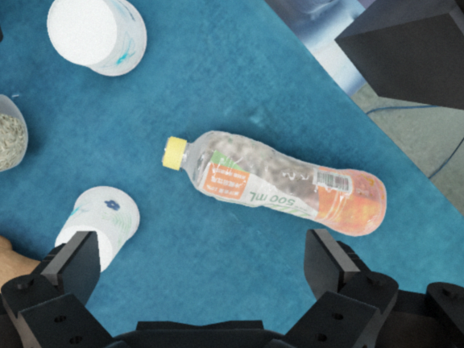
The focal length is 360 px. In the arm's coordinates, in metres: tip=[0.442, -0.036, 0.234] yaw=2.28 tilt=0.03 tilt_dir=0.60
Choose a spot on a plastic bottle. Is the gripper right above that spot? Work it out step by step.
Plastic bottle: at (209, 168)
Spot straight below the gripper: (204, 152)
Offset right in the image ≈ 0.004 m
Offset up in the image ≈ -0.012 m
Image right, in the arm's axes = (cos(yaw), sin(yaw)) = (cos(2.28), sin(2.28)) = (-0.651, 0.759)
Image up, in the arm's axes = (-sin(yaw), cos(yaw)) = (-0.759, -0.651)
Move = offset right * image right + offset up * image up = 0.004 * (-0.651, 0.759) + (-0.012) * (-0.759, -0.651) = (0.007, 0.011) m
New position = tip + move = (0.442, -0.036) + (0.007, 0.011) = (0.449, -0.025) m
Length of the move = sqrt(0.007^2 + 0.011^2) = 0.013 m
Lined up (within 0.02 m)? 0.013 < 0.02, so yes
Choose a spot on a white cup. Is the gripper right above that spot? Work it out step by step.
White cup: at (113, 44)
Spot straight below the gripper: (204, 152)
Offset right in the image ≈ -0.070 m
Offset up in the image ≈ 0.090 m
Image right, in the arm's axes = (cos(yaw), sin(yaw)) = (cos(2.28), sin(2.28)) = (-0.651, 0.759)
Image up, in the arm's axes = (-sin(yaw), cos(yaw)) = (-0.759, -0.651)
Move = offset right * image right + offset up * image up = -0.070 * (-0.651, 0.759) + 0.090 * (-0.759, -0.651) = (-0.023, -0.112) m
New position = tip + move = (0.442, -0.036) + (-0.023, -0.112) = (0.419, -0.148) m
Length of the move = sqrt((-0.023)^2 + (-0.112)^2) = 0.114 m
Lined up (within 0.02 m)? 0.114 >= 0.02, so no
